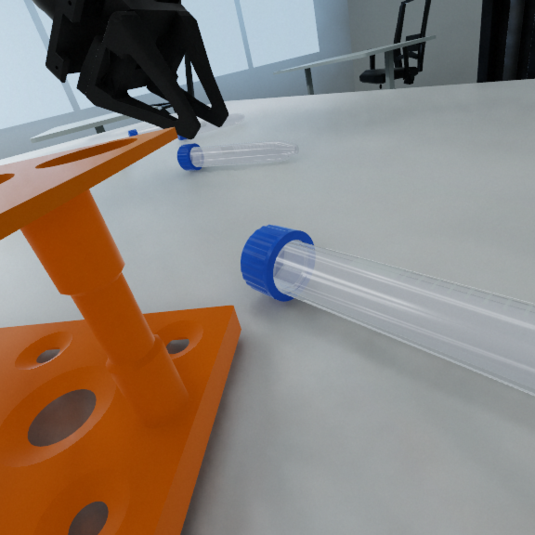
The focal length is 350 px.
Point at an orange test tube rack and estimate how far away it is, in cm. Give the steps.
Pixel: (38, 493)
Endpoints: (78, 147), (78, 512)
Span in pixels = 512 - 147 = 365 px
Actual span ≈ 6.5 cm
Distance = focal length * actual span / span in pixels = 350 * 6.5 / 365 = 6.2 cm
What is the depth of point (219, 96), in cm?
27.7
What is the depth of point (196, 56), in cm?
26.8
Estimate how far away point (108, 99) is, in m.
0.250
